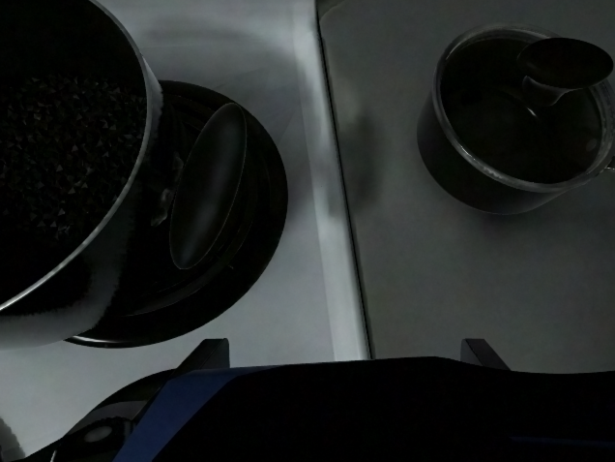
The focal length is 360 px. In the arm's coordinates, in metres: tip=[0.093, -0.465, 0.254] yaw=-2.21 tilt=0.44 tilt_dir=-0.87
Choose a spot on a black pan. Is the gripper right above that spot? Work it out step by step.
Black pan: at (447, 175)
Going straight down, the gripper lands at: (327, 346)
Offset right in the picture ≈ 0.093 m
Offset up in the picture ≈ 0.131 m
Picture right, in the arm's axes = (cos(yaw), sin(yaw)) = (cos(-2.21), sin(-2.21)) = (-0.597, -0.803)
Picture up, in the arm's axes = (-sin(yaw), cos(yaw)) = (0.803, -0.597)
Move = offset right × picture right + offset up × picture up = 0.093 × (-0.597, -0.803) + 0.131 × (0.803, -0.597) = (0.050, -0.153) m
Target = tip + move = (0.093, -0.465) + (0.050, -0.153) = (0.143, -0.618) m
Length of the move = √(0.050² + (-0.153)²) = 0.161 m
Lined up (within 0.02 m)? 0.161 ≥ 0.02, so no
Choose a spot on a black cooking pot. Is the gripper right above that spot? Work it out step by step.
Black cooking pot: at (172, 174)
Going straight down, the gripper lands at: (327, 346)
Offset right in the picture ≈ -0.095 m
Offset up in the picture ≈ 0.095 m
Picture right, in the arm's axes = (cos(yaw), sin(yaw)) = (cos(-2.21), sin(-2.21)) = (-0.597, -0.803)
Picture up, in the arm's axes = (-sin(yaw), cos(yaw)) = (0.803, -0.597)
Move = offset right × picture right + offset up × picture up = -0.095 × (-0.597, -0.803) + 0.095 × (0.803, -0.597) = (0.133, 0.020) m
Target = tip + move = (0.093, -0.465) + (0.133, 0.020) = (0.226, -0.445) m
Length of the move = √(0.133² + 0.020²) = 0.134 m
Lined up (within 0.02 m)? 0.134 ≥ 0.02, so no
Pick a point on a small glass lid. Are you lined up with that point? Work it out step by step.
Small glass lid: at (502, 76)
Going straight down, the gripper lands at: (327, 346)
Offset right in the picture ≈ 0.121 m
Offset up in the picture ≈ 0.189 m
Picture right, in the arm's axes = (cos(yaw), sin(yaw)) = (cos(-2.21), sin(-2.21)) = (-0.597, -0.803)
Picture up, in the arm's axes = (-sin(yaw), cos(yaw)) = (0.803, -0.597)
Move = offset right × picture right + offset up × picture up = 0.121 × (-0.597, -0.803) + 0.189 × (0.803, -0.597) = (0.080, -0.210) m
Target = tip + move = (0.093, -0.465) + (0.080, -0.210) = (0.173, -0.675) m
Length of the move = √(0.080² + (-0.210)²) = 0.225 m
Lined up (within 0.02 m)? 0.225 ≥ 0.02, so no
